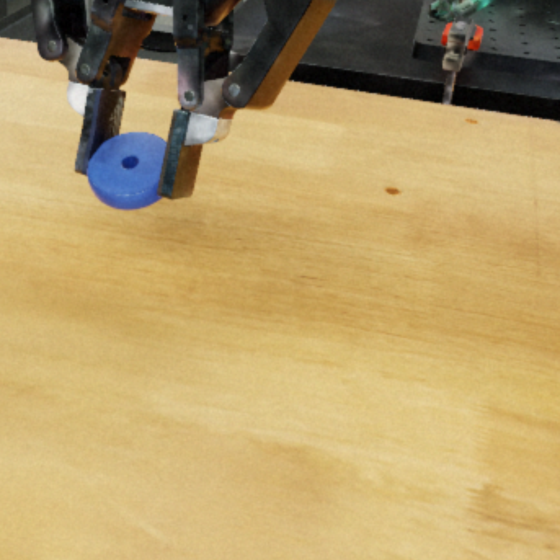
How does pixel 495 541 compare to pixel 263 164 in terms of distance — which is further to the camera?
pixel 263 164

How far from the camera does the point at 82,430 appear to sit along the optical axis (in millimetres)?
346

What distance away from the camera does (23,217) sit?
0.473m

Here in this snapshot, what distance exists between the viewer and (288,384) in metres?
0.379

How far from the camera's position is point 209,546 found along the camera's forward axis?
0.306 metres

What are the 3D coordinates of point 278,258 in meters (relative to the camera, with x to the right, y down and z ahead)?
(-0.001, -0.011, 0.460)

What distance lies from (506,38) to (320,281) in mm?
399

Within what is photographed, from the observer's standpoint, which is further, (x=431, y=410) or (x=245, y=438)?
(x=431, y=410)

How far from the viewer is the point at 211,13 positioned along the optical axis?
1.214 feet

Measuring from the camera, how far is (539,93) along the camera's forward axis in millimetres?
683

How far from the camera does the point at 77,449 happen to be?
337 mm

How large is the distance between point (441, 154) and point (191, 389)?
280 mm

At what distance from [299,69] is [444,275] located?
0.979ft

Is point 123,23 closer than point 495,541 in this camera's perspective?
No

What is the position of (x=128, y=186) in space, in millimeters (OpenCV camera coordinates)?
(-63, -39, 386)

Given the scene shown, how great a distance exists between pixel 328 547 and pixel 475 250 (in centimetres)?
21.9

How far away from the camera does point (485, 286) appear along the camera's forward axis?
455 millimetres
